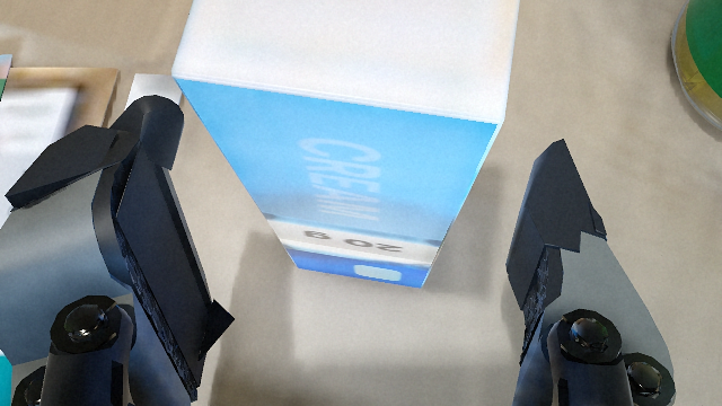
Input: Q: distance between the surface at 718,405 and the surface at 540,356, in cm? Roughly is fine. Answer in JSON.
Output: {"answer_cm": 11}
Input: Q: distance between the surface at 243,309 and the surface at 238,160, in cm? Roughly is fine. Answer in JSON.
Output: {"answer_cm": 9}
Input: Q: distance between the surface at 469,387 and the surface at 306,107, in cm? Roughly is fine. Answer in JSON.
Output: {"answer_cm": 12}
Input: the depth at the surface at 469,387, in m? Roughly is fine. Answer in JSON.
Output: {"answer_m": 0.16}
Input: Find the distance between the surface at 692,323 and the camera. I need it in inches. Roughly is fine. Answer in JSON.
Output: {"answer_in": 7}
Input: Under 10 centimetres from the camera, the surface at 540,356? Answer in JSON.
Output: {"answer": true}
